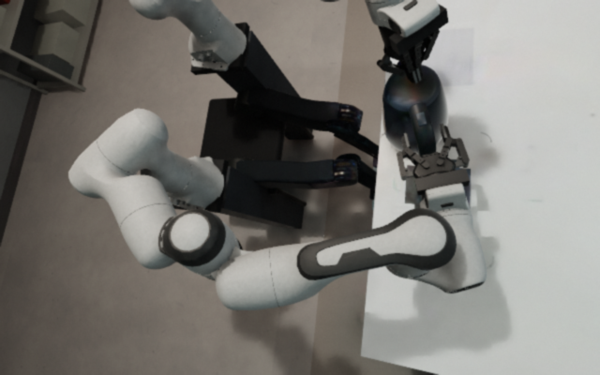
### Can you tell how far the surface at (177, 181) is from the camera, in mm?
882

### Assess if the surface at (343, 238) is at a larger distance from the camera than the surface at (198, 357). Reply YES or NO.
NO

### Estimate how far from the lens the surface at (197, 92) is. Give it in mm.
2190

### I'm trying to tell which is farther from the camera, the surface at (292, 31) or the surface at (150, 123).
surface at (292, 31)

### how far away is the surface at (189, 21) from the camera in this shot
Give it in mm.
952

### How far would I have to move to get from the surface at (189, 21) to the surface at (198, 357) in a straight line, in mm?
1664

